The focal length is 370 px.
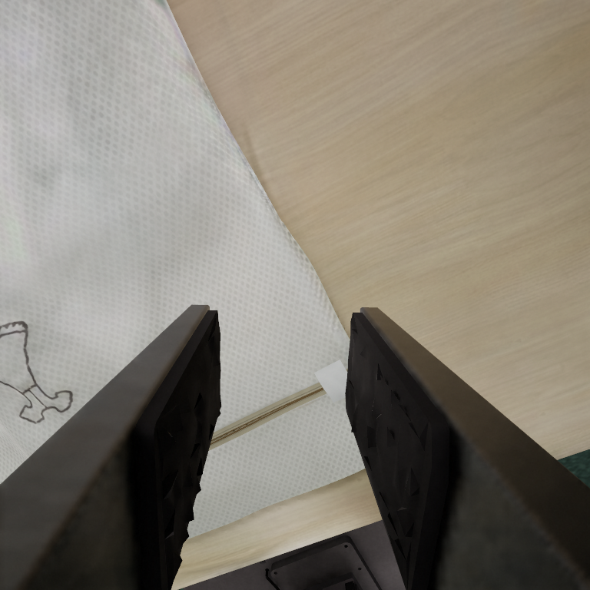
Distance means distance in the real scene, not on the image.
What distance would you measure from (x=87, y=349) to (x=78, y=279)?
0.047 m

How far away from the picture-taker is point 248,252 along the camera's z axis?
253 millimetres

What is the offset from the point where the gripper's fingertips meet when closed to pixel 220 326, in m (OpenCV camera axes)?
(-0.050, 0.008, 0.182)

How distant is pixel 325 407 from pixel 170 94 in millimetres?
231

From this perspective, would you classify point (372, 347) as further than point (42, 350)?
No

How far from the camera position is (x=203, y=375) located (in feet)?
0.205

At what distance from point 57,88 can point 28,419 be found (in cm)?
21.0

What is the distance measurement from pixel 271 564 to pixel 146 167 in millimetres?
784

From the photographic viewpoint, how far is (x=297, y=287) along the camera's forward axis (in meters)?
0.260

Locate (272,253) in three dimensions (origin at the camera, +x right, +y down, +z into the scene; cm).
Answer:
(-1.5, -2.8, 25.3)

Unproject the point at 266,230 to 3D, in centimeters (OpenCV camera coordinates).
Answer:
(-1.9, -4.3, 24.9)

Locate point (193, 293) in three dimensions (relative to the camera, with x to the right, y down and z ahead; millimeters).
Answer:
(-70, -1, 260)

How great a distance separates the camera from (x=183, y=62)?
22.4 cm

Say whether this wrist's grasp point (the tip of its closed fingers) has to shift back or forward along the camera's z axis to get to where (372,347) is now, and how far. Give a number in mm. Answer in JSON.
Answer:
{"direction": "back", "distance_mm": 20}

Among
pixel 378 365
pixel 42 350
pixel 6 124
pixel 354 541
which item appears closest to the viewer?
pixel 378 365

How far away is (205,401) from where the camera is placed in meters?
0.063

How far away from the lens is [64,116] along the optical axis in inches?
8.21

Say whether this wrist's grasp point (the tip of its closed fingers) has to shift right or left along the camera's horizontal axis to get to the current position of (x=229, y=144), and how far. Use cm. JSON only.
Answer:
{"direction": "left", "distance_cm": 3.9}

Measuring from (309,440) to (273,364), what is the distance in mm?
69

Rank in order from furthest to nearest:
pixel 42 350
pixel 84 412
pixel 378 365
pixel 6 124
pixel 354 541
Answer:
pixel 354 541 > pixel 42 350 > pixel 6 124 > pixel 378 365 > pixel 84 412

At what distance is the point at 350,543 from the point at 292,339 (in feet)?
2.003

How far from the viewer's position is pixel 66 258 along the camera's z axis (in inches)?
9.05

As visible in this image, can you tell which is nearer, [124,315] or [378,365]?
[378,365]

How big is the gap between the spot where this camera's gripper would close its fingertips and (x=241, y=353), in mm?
189

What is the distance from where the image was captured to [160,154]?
8.66 inches

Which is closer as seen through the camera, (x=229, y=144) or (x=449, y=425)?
(x=449, y=425)

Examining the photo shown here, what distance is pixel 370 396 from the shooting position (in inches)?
2.52
